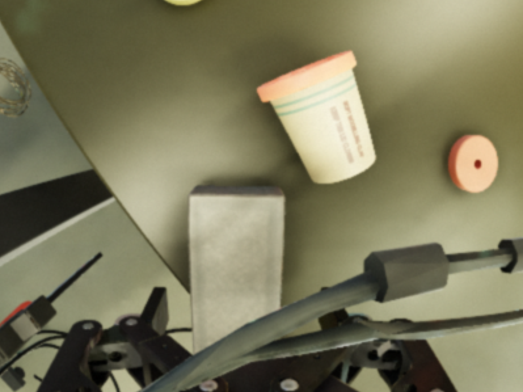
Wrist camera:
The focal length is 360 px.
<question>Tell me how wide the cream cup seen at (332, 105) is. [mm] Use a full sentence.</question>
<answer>Edge to edge, the cream cup seen at (332, 105) spans 39 mm.</answer>
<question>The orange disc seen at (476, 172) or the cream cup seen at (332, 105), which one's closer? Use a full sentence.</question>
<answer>The cream cup seen at (332, 105) and the orange disc seen at (476, 172) differ in depth, and the closer of them is the cream cup.</answer>
